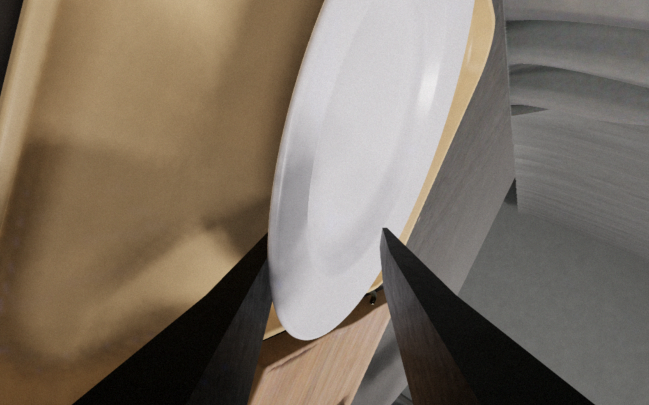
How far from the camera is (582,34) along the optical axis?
36.6 centimetres

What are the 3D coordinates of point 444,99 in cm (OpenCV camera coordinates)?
(7.7, -6.6, 25.3)

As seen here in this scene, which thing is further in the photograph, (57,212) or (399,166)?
(399,166)

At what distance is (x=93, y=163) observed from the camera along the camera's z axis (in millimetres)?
97

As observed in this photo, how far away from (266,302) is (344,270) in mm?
89

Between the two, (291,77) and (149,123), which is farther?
(291,77)

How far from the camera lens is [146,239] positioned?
12.0 centimetres

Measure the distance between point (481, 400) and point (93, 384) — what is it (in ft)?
0.357

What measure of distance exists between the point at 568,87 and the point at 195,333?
0.537 meters

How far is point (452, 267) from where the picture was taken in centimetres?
81.2

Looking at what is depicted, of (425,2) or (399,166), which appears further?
(399,166)

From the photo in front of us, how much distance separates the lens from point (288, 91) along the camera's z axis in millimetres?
147

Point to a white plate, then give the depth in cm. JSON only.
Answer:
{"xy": [321, 243], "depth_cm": 18.8}

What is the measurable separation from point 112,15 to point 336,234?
0.465 feet

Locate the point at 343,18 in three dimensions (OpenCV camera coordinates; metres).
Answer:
(0.005, -0.048, 0.102)

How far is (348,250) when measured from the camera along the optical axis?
0.215 m

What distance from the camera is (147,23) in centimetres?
9.4

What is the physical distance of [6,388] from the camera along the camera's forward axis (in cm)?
9.4
